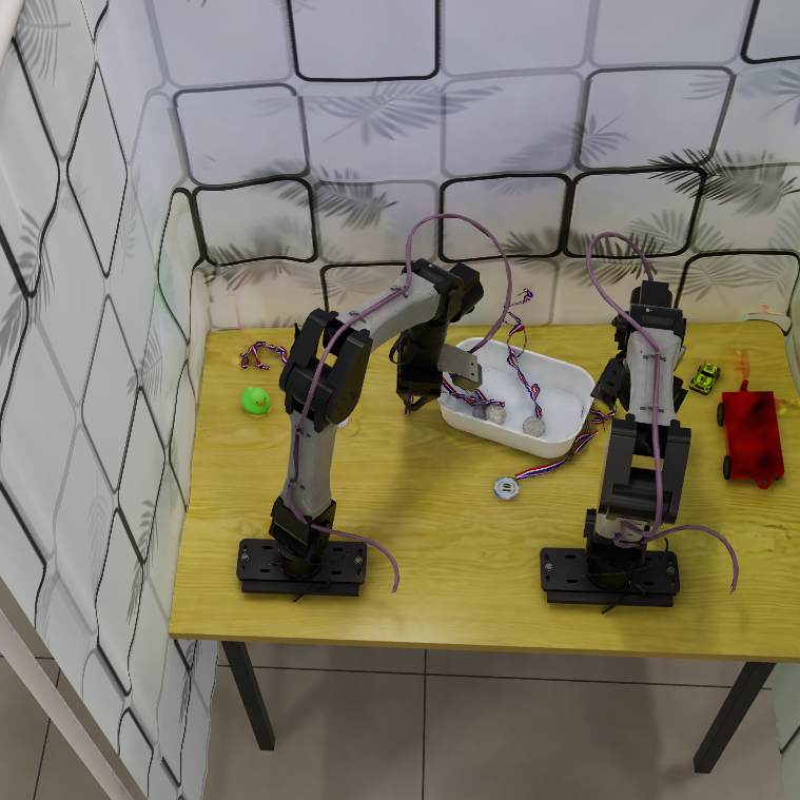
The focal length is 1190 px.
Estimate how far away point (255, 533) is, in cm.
190.3
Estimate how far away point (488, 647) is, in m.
1.761
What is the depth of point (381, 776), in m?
2.409
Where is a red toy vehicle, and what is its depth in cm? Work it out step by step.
Position in the image: (743, 437)
Edge pixels: (724, 438), (778, 430)
Apparent size = √((778 - 724)² + (438 - 430)²) = 55 px
Actual size ≈ 8.4 cm
Distance = focal length × actual size / apparent size = 1190 × 8.4 / 55 = 181.7 cm
